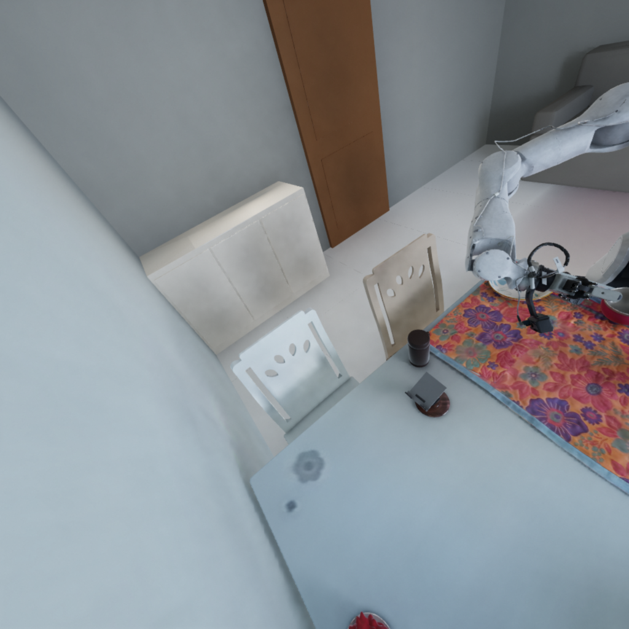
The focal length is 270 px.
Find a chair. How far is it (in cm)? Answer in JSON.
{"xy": [319, 385], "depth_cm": 120.0}
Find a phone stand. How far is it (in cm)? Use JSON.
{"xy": [427, 387], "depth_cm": 79.0}
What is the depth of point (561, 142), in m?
0.726
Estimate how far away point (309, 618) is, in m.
0.628
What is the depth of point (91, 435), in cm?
38.9
